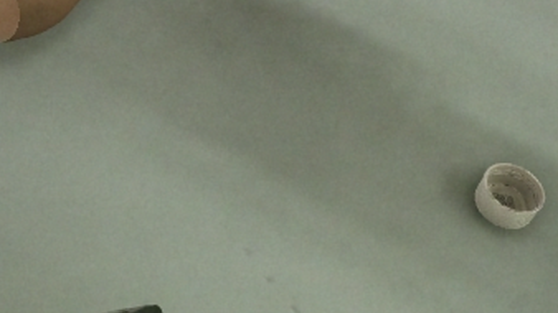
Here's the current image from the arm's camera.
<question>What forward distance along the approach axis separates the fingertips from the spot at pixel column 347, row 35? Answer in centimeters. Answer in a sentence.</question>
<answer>Depth-wise, along the approach, the spot at pixel column 347, row 35 lies in front of the fingers by 27cm.</answer>
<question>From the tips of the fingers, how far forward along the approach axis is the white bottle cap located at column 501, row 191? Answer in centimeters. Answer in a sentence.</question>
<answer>For the fingertips to be even with the white bottle cap located at column 501, row 191, the arm must advance 17cm.</answer>
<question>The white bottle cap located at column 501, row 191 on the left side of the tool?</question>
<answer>no</answer>
